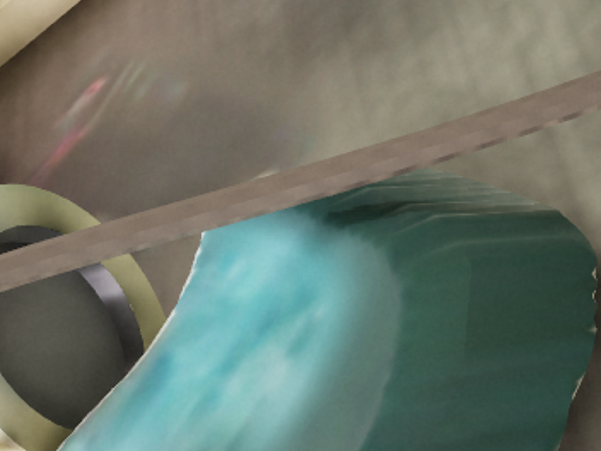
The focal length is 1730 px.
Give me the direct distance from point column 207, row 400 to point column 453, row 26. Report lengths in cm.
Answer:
10.6 centimeters
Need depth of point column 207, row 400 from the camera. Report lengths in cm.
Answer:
23.6 centimeters
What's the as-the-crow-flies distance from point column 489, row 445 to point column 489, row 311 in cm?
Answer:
1.9 centimeters
